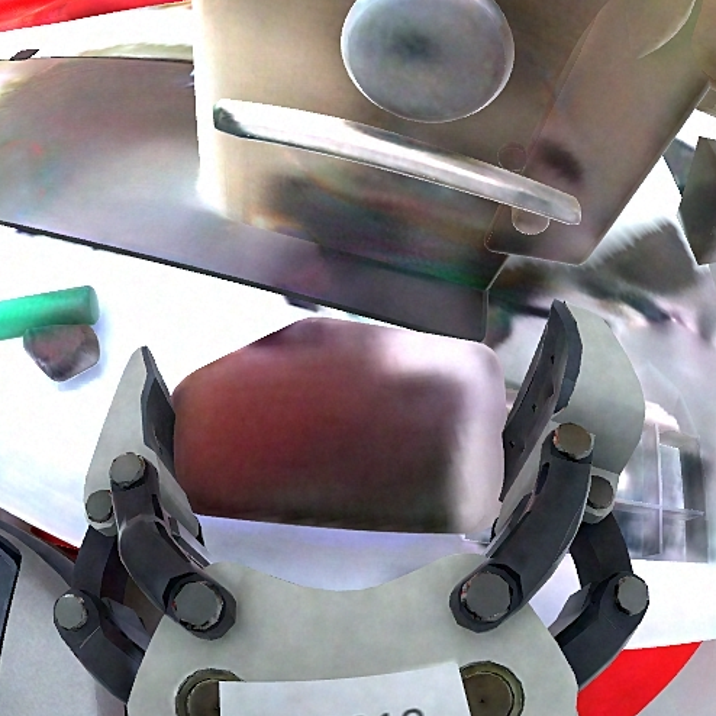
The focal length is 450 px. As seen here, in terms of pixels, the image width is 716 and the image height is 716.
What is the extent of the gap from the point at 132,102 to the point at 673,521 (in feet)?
1.266

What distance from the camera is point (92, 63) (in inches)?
9.82

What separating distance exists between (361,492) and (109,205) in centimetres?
17.8

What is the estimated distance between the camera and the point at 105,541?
80 mm

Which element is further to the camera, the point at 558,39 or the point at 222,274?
the point at 222,274

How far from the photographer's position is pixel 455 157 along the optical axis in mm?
123

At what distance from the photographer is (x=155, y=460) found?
0.293 feet

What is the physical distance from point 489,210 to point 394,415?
87 mm

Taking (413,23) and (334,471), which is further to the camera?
(334,471)

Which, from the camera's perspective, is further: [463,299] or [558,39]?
[463,299]

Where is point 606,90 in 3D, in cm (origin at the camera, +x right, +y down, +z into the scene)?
(7.4, -7.8, 10.2)

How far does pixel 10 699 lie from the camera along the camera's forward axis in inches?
12.13

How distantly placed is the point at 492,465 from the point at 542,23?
12.7 centimetres

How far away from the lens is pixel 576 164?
129mm

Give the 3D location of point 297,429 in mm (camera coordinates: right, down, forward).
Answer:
(-16, 19, 120)

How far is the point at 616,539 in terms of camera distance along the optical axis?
0.078 m

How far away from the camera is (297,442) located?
118 millimetres
